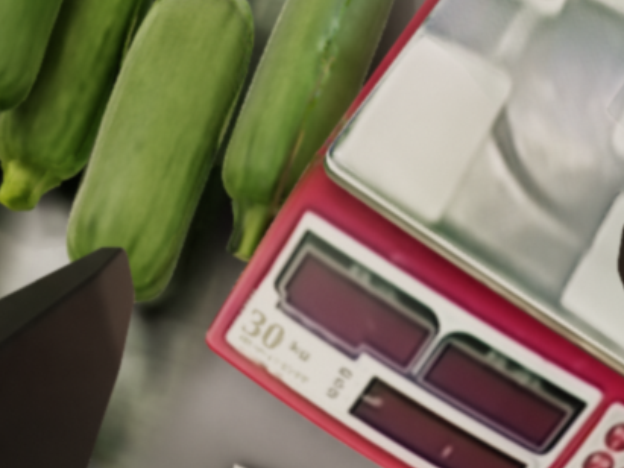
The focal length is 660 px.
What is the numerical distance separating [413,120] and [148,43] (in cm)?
15.5

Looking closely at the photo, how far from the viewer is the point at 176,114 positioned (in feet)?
1.06

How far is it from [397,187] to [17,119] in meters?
0.21

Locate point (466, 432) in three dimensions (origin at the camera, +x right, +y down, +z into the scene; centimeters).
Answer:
(6.8, 9.2, 28.8)

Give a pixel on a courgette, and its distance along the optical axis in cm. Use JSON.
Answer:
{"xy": [161, 119], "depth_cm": 32.1}

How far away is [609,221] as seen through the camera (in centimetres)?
26.2

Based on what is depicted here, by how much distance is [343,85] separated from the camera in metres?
0.35

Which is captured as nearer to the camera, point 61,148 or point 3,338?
point 3,338

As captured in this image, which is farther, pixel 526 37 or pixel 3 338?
pixel 526 37

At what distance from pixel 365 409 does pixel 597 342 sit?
4.24 inches

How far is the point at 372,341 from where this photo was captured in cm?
29.2

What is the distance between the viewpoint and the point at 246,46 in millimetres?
356

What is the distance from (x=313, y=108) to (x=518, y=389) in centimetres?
17.2

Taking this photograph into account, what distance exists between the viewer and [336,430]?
30.4cm

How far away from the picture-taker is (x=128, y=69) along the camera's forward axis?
334 millimetres

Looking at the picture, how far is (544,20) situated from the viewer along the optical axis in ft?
0.95

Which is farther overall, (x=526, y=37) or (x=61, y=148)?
(x=61, y=148)

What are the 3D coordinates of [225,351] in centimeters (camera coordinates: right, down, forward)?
(-4.1, 5.7, 31.2)
